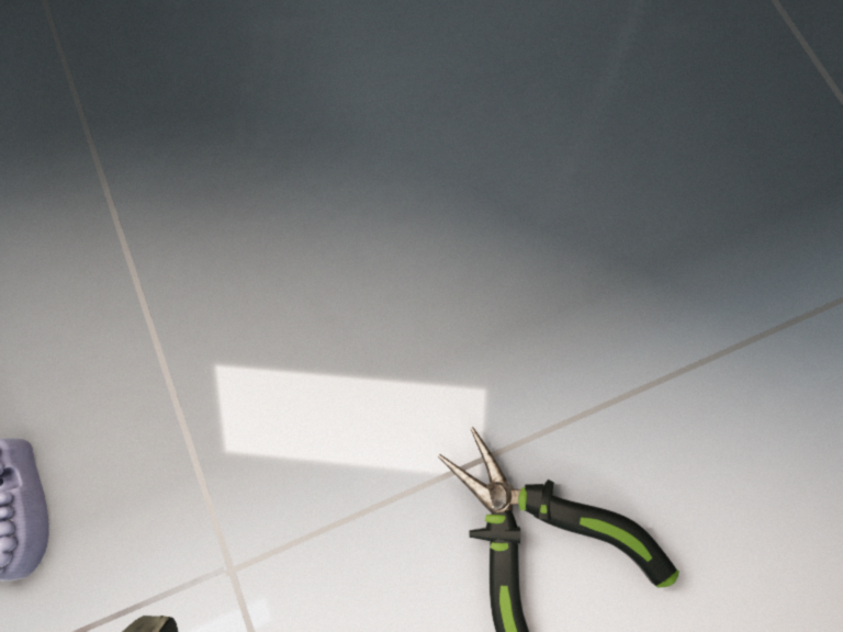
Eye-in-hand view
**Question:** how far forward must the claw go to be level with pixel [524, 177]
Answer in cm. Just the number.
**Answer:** 29.5

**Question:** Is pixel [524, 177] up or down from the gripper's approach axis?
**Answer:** down

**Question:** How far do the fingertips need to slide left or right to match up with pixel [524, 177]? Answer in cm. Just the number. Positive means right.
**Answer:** 3.4

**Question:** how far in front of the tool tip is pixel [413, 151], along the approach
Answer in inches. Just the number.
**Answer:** 12.2

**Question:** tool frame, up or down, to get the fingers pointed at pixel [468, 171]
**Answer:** down

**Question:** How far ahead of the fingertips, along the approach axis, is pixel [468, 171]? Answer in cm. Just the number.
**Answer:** 29.9

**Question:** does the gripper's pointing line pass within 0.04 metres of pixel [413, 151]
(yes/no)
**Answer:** Yes.

